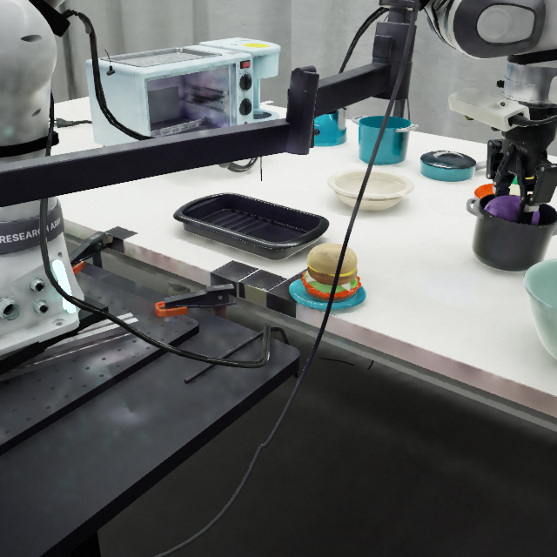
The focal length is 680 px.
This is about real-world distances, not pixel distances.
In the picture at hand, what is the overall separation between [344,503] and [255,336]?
0.87 metres

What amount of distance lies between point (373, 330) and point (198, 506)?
37.14 inches

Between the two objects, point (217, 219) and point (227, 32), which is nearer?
point (217, 219)

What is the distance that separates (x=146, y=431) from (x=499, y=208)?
0.59 metres

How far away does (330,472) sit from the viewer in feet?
5.60

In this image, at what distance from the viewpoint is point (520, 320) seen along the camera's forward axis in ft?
2.86

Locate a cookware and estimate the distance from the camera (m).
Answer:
[444, 158], 1.365 m

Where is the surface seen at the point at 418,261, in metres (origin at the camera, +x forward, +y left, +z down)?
(1.026, -0.212, -0.026)

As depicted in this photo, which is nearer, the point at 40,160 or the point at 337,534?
the point at 40,160

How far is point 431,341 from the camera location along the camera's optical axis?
0.82 m

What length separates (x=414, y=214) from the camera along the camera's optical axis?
1198 mm

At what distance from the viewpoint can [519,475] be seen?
170.3cm

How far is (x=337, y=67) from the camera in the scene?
201.4 centimetres

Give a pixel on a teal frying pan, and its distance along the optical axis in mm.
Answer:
(449, 176), 1347 mm

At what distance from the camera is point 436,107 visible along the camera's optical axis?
1.84 metres

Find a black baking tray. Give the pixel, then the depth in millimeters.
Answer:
(285, 231), 1119 millimeters

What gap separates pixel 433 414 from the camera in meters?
1.92

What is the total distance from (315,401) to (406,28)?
1.46 metres

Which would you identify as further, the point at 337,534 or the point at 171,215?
the point at 337,534

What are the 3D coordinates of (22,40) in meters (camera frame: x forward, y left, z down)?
(0.637, 0.242, -0.225)
